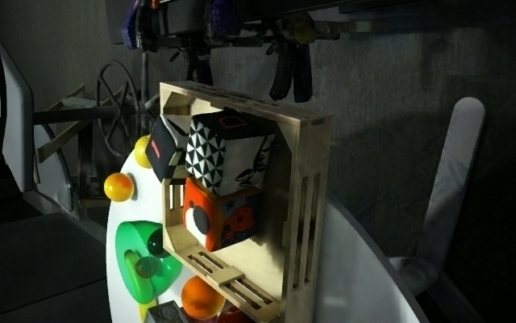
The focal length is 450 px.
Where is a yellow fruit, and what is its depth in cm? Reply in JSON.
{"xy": [119, 192], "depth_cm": 91.8}
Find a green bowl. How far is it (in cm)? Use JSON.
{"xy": [136, 262], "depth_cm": 87.8}
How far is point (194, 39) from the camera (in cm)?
72.2
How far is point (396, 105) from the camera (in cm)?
127.8
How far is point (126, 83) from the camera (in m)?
1.93
